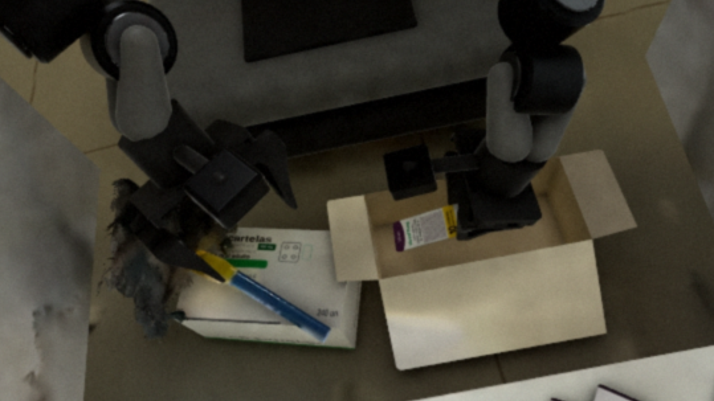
Q: how far is the spot at column 632, row 326 from the spot at column 485, row 307 in real life
(in inches) Just the number.
A: 6.8
Q: Tell me the distance between the spot at column 380, row 183 and the spot at column 323, row 271. (in inches) Just the number.
A: 7.5
Q: Give me the range from the camera to the spot at column 485, row 307. (in inches) Just the number.
A: 22.6
Q: How long would a straight line from the spot at column 285, row 315 to the spot at column 341, row 91 be? (in inches) Just the number.
A: 10.1
Q: what depth is the spot at column 323, row 271 at
(in inches) Just the number.
A: 22.8
Q: Quick sanity check: the spot at column 285, row 315 more than 40 inches out from the camera?
A: nope
Q: Which is closest to the camera between the spot at column 492, row 135 and the spot at column 380, row 183?
A: spot at column 492, row 135
Q: Is the camera more than 57 inches away from the spot at column 632, row 326?
A: nope
